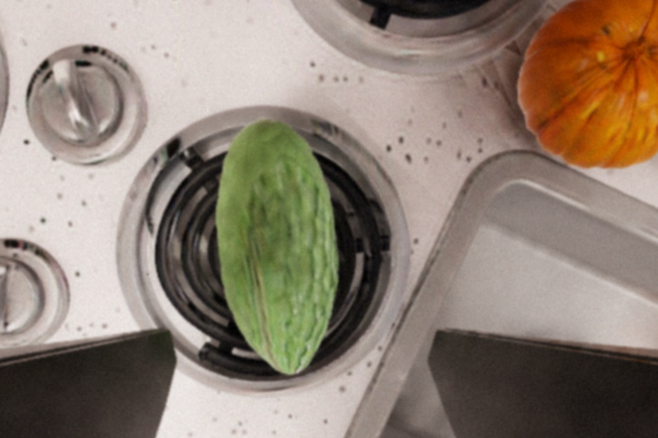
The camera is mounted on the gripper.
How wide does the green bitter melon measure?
41mm.
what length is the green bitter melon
92mm.
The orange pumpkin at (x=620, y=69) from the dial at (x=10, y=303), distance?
255mm.
